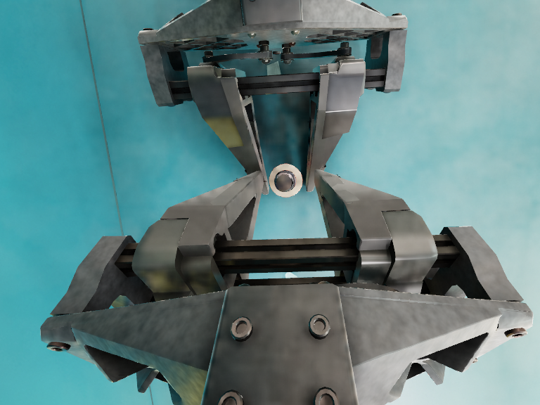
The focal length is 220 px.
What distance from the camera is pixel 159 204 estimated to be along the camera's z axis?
218mm

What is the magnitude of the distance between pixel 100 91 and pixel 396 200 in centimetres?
24.8

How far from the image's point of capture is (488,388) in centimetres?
20.7

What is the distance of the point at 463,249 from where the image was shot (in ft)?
0.24

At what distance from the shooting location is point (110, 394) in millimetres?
255

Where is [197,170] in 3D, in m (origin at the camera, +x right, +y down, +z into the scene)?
(-0.062, -0.029, 0.209)

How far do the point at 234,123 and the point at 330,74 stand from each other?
63 mm

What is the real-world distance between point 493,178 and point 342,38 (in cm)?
18.2

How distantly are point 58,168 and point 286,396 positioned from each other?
272 mm

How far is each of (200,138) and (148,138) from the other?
46 mm

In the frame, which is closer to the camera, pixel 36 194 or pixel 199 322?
pixel 199 322

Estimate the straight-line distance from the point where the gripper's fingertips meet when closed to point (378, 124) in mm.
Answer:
99

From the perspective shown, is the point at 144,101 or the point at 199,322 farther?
the point at 144,101

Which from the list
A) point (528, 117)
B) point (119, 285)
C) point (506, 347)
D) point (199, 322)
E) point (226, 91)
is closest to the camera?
point (199, 322)

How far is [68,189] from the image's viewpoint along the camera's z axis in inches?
8.88

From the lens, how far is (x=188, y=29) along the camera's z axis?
0.397 feet

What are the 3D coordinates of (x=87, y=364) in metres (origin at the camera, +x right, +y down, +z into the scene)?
(-0.181, 0.165, 0.252)

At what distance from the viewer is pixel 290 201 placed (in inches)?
8.00

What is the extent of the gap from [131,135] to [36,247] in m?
0.14

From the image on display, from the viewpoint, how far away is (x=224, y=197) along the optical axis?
106 mm

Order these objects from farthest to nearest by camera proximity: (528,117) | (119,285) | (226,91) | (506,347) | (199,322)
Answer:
(506,347) > (528,117) > (226,91) > (119,285) > (199,322)

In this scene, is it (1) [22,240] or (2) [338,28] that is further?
(1) [22,240]

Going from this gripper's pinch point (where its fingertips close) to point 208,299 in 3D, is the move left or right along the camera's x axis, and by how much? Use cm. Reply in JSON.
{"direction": "left", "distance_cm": 3.1}

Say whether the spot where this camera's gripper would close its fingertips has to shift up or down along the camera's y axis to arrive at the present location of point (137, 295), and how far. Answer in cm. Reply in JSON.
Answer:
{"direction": "down", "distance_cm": 5.9}

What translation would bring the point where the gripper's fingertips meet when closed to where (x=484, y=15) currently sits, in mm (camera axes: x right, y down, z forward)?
(163, -135, 2)

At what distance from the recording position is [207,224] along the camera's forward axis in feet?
0.29

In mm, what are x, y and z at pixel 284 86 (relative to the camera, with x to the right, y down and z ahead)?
(11, -73, 138)
